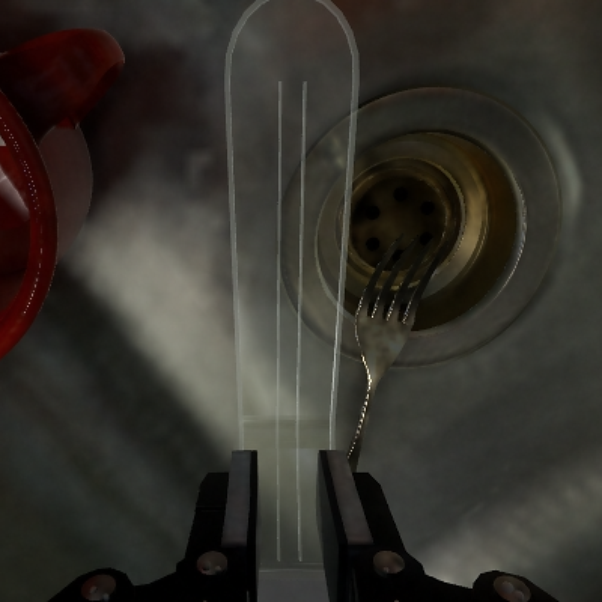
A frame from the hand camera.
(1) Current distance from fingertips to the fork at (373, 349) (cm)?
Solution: 10.3
